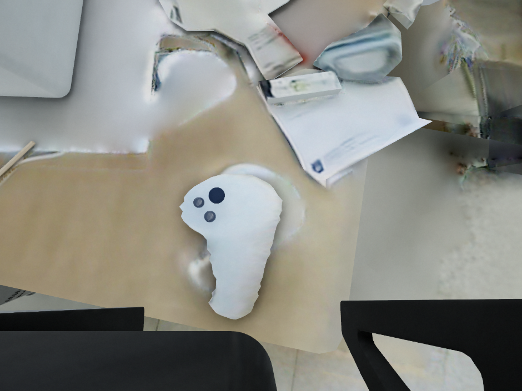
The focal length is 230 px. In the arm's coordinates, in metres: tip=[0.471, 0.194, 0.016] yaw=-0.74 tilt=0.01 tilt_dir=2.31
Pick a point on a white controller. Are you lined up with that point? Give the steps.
White controller: at (227, 225)
Going straight down, the gripper lands at: (243, 264)
Error right in the image ≈ -0.014 m
Error up in the image ≈ 0.035 m
Image right, in the arm's axes = (cos(yaw), sin(yaw)) = (cos(-0.74), sin(-0.74)) = (0.738, -0.674)
Image up, in the arm's axes = (-sin(yaw), cos(yaw)) = (0.674, 0.738)
Move = error right * image right + error up * image up = -0.014 * (0.738, -0.674) + 0.035 * (0.674, 0.738) = (0.013, 0.035) m
New position = tip + move = (0.471, 0.194) + (0.013, 0.035) = (0.484, 0.229) m
Distance to move = sqrt(0.013^2 + 0.035^2) = 0.037 m
Lined up (within 0.02 m)? 0.037 >= 0.02, so no
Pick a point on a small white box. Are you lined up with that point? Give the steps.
Small white box: at (286, 90)
Going straight down, the gripper lands at: (243, 264)
Error right in the image ≈ 0.045 m
Error up in the image ≈ 0.171 m
Image right, in the arm's axes = (cos(yaw), sin(yaw)) = (cos(-0.74), sin(-0.74)) = (0.738, -0.674)
Image up, in the arm's axes = (-sin(yaw), cos(yaw)) = (0.674, 0.738)
Move = error right * image right + error up * image up = 0.045 * (0.738, -0.674) + 0.171 * (0.674, 0.738) = (0.148, 0.096) m
New position = tip + move = (0.471, 0.194) + (0.148, 0.096) = (0.619, 0.290) m
Distance to move = sqrt(0.148^2 + 0.096^2) = 0.176 m
Lined up (within 0.02 m)? 0.176 >= 0.02, so no
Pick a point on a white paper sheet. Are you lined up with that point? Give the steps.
White paper sheet: at (372, 127)
Going straight down, the gripper lands at: (243, 264)
Error right in the image ≈ 0.137 m
Error up in the image ≈ 0.133 m
Image right, in the arm's axes = (cos(yaw), sin(yaw)) = (cos(-0.74), sin(-0.74)) = (0.738, -0.674)
Image up, in the arm's axes = (-sin(yaw), cos(yaw)) = (0.674, 0.738)
Move = error right * image right + error up * image up = 0.137 * (0.738, -0.674) + 0.133 * (0.674, 0.738) = (0.191, 0.006) m
New position = tip + move = (0.471, 0.194) + (0.191, 0.006) = (0.662, 0.200) m
Distance to move = sqrt(0.191^2 + 0.006^2) = 0.191 m
Lined up (within 0.02 m)? 0.191 >= 0.02, so no
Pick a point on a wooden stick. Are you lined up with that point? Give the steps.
Wooden stick: at (11, 161)
Going straight down, the gripper lands at: (243, 264)
Error right in the image ≈ -0.242 m
Error up in the image ≈ 0.099 m
Image right, in the arm's axes = (cos(yaw), sin(yaw)) = (cos(-0.74), sin(-0.74)) = (0.738, -0.674)
Image up, in the arm's axes = (-sin(yaw), cos(yaw)) = (0.674, 0.738)
Move = error right * image right + error up * image up = -0.242 * (0.738, -0.674) + 0.099 * (0.674, 0.738) = (-0.112, 0.236) m
New position = tip + move = (0.471, 0.194) + (-0.112, 0.236) = (0.359, 0.430) m
Distance to move = sqrt((-0.112)^2 + 0.236^2) = 0.261 m
Lined up (within 0.02 m)? 0.261 >= 0.02, so no
